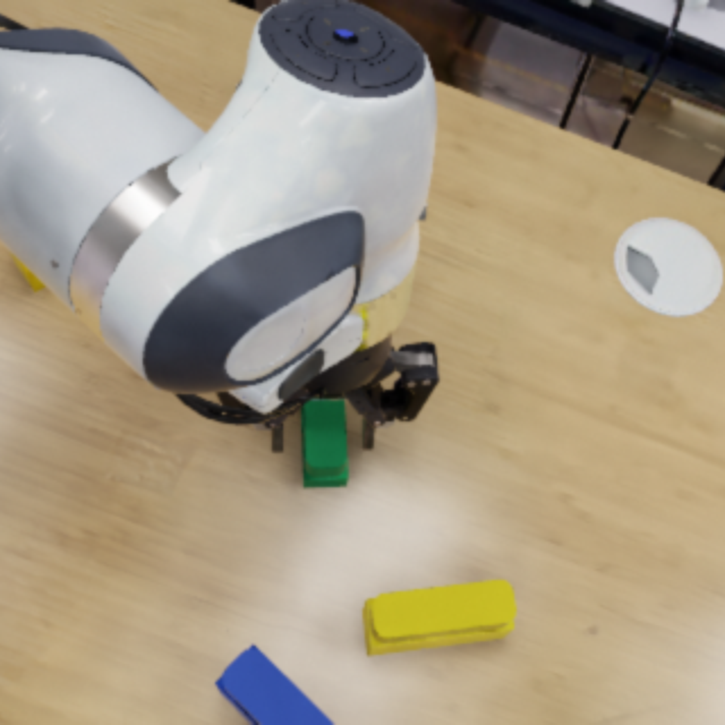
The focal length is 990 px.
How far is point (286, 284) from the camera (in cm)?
39.4
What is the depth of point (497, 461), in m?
0.74
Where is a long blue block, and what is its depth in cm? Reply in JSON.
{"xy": [261, 698], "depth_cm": 57.0}
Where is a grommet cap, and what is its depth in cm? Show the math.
Position in the image: (696, 279)
Edge pixels: (618, 266), (720, 266)
Span in the image = 720 − 618 = 102 px
Actual span ≈ 9.0 cm
Distance from the camera = focal length × actual span ÷ span in the image = 990 × 9.0 ÷ 102 = 87.4 cm
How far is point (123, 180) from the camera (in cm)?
38.8
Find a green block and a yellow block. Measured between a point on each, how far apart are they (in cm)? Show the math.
Green block: at (331, 465), depth ≈ 67.3 cm
Yellow block: at (465, 621), depth ≈ 62.6 cm
Gap across the image ≈ 13.1 cm
Depth gap = 67.3 − 62.6 = 4.7 cm
Straight-line distance = √(gap across the image² + depth gap²) = √(13.1² + 4.7²) = 13.9 cm
